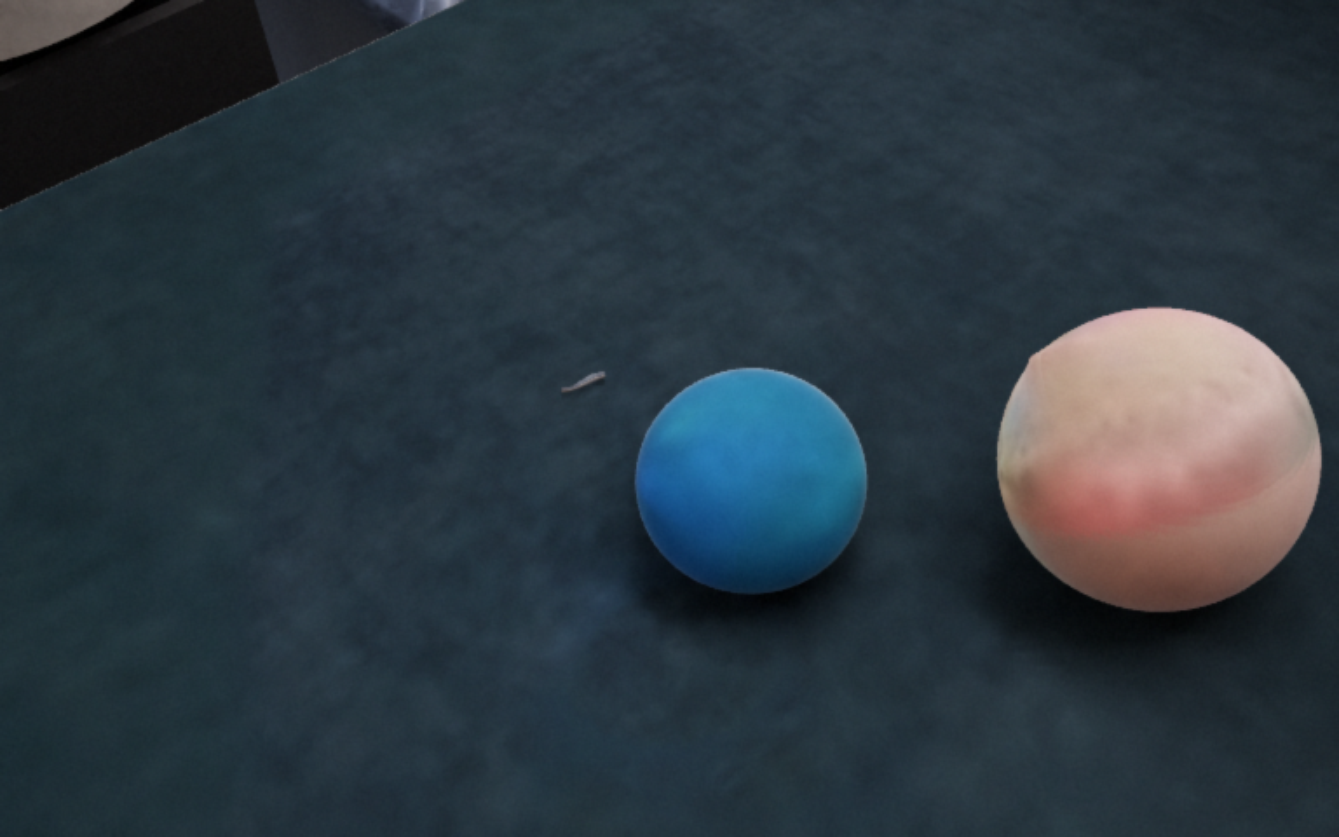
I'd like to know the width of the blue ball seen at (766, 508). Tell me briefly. Approximately 4.9 cm.
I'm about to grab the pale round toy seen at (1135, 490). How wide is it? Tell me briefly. My estimate is 6.3 cm.
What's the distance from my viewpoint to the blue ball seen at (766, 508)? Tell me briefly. It's roughly 35.8 cm from the lens.
